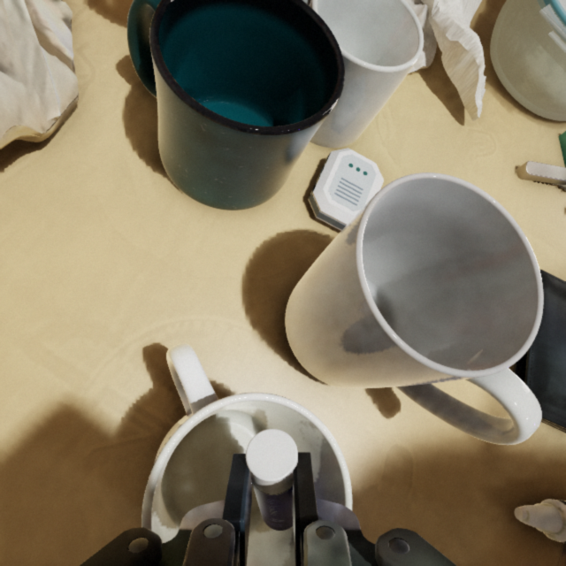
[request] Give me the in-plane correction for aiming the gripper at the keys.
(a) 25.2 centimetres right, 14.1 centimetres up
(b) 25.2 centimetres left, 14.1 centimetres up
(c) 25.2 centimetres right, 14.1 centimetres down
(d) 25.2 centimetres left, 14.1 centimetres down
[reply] a
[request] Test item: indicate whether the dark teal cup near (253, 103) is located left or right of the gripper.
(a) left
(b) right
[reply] a
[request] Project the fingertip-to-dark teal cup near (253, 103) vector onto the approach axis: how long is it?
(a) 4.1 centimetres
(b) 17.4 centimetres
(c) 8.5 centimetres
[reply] b
